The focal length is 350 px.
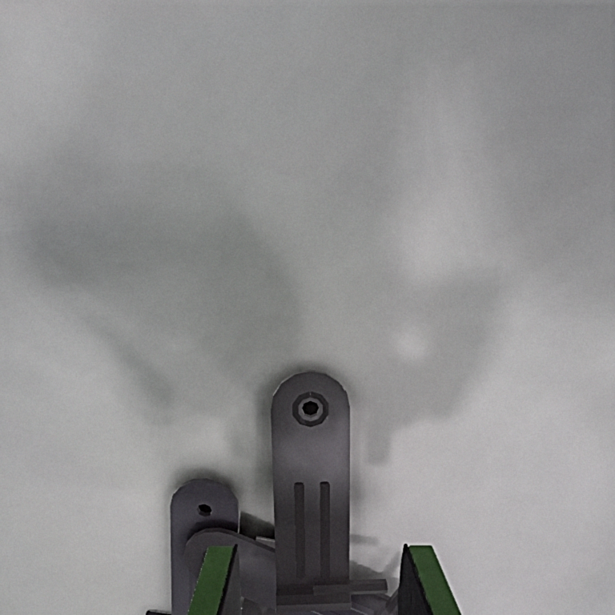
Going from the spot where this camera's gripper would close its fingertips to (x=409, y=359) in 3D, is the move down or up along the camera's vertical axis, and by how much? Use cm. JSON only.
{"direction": "up", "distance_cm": 6.2}

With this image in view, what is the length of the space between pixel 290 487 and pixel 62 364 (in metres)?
0.10

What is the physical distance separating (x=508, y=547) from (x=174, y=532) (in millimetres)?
146

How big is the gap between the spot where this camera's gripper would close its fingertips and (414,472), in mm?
56

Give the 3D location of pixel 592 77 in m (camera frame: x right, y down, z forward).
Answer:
(0.084, -0.068, 0.103)

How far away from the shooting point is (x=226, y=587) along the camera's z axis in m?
0.09

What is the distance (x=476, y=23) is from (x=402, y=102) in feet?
0.09

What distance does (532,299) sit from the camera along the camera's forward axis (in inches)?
4.79

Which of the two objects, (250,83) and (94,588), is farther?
(94,588)

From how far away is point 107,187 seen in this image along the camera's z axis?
12.0 cm

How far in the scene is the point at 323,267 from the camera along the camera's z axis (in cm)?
12.3

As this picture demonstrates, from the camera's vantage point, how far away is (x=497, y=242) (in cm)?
11.7

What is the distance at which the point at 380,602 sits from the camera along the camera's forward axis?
0.15m

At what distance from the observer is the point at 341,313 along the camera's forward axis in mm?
127

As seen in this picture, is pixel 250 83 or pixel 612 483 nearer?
pixel 250 83

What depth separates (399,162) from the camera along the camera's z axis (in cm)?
11.2

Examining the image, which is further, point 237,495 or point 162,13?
point 237,495

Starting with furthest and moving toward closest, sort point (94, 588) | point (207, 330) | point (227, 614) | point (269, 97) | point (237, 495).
point (94, 588) → point (237, 495) → point (207, 330) → point (269, 97) → point (227, 614)

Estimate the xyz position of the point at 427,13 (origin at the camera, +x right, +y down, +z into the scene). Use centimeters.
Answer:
(3.5, -8.5, 10.1)

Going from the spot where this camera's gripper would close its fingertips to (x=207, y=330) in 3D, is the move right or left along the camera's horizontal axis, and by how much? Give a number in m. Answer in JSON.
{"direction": "left", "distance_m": 0.042}

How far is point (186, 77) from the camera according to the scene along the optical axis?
109 mm

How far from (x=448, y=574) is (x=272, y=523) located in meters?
0.08

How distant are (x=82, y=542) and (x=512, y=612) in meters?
0.20

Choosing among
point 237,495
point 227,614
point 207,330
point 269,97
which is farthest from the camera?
point 237,495

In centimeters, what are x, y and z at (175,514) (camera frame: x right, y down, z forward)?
(-5.7, 9.0, 15.1)

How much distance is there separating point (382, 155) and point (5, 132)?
12.6cm

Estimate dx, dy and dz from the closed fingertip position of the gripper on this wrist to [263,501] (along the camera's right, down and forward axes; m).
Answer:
(-0.023, 0.004, 0.045)
